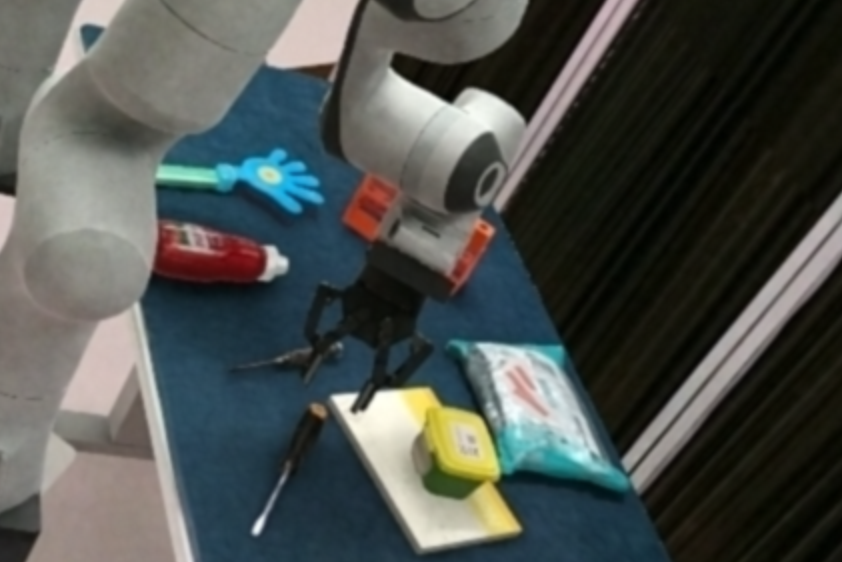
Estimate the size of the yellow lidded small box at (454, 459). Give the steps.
True size ≈ 10.4 cm
Endpoints: (436, 406), (467, 497)
Size in pixels = sqrt((467 - 436)^2 + (497 - 406)^2) = 96 px
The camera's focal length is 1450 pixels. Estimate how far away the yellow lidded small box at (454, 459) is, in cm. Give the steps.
Distance from the camera = focal length * true size / size in pixels = 1450 * 10.4 / 96 = 157.1 cm
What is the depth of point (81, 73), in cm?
111.0
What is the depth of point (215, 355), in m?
1.620
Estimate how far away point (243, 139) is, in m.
1.976
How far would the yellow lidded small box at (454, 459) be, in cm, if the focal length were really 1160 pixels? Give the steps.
Distance from the camera = focal length * true size / size in pixels = 1160 * 10.4 / 96 = 125.7 cm
